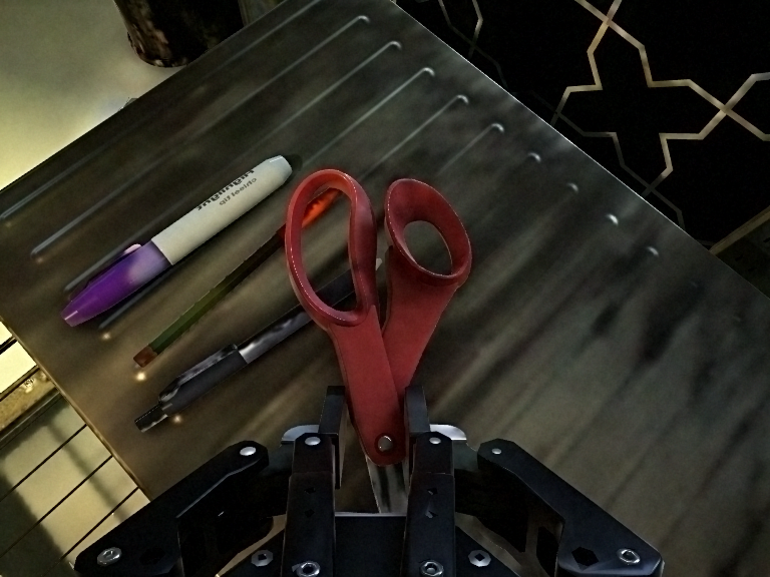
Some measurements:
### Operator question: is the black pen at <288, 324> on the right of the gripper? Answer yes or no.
no

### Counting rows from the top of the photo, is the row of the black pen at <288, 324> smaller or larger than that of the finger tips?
smaller

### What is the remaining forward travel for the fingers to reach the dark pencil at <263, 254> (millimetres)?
88 millimetres

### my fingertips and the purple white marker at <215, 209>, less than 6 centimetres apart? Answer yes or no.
no

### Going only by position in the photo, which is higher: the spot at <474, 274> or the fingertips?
the spot at <474, 274>

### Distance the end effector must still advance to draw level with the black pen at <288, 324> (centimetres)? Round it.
6 centimetres

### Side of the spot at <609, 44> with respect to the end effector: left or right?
right

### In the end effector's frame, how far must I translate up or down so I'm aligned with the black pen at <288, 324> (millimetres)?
up 12 millimetres

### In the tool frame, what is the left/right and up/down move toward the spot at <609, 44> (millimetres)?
right 177 millimetres / up 164 millimetres

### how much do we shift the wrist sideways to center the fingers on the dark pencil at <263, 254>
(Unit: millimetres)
left 60 millimetres

